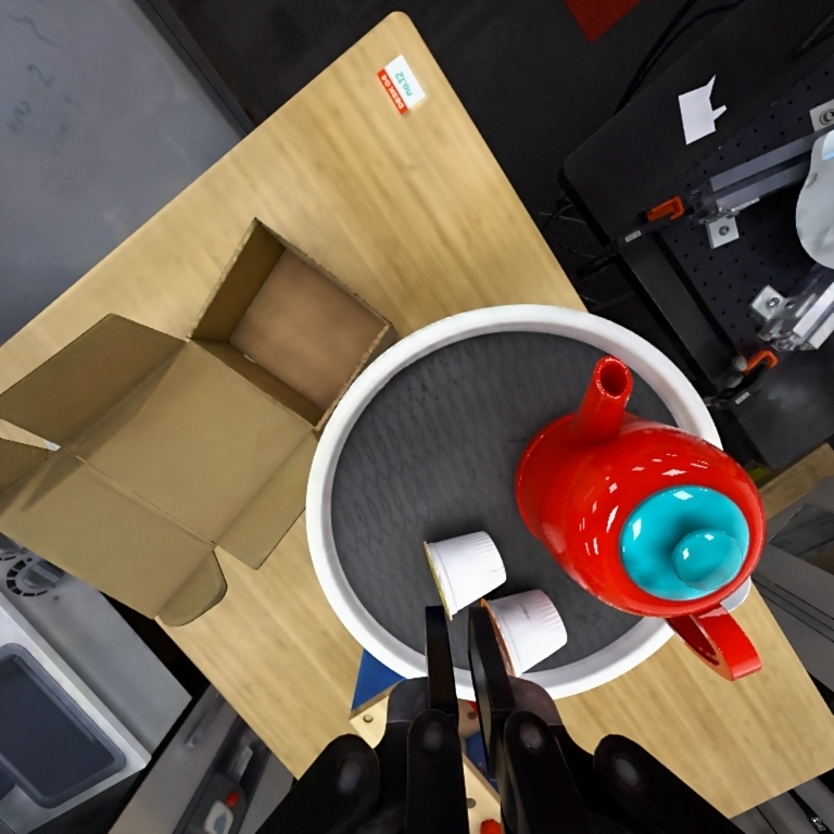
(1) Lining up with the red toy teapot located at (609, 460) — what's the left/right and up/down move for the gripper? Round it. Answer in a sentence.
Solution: Correction is 8 cm right and 6 cm up.
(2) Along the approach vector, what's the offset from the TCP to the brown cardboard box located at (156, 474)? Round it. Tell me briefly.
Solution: Roughly 17 cm ahead of the tips.
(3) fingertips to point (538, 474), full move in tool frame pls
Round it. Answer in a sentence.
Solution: That's 6 cm right, 4 cm up and 7 cm forward.
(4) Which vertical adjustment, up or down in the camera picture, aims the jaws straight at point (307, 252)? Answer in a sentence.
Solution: Camera frame says up.
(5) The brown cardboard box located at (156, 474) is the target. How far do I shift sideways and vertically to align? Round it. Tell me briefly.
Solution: 27 cm left and 0 cm up.
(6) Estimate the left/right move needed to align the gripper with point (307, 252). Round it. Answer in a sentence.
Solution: It comes to 15 cm left.
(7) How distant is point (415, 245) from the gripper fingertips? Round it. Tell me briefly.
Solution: About 38 cm straight-line.
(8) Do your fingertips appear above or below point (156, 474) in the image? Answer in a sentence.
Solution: The fingertips appear below point (156, 474) in the image.
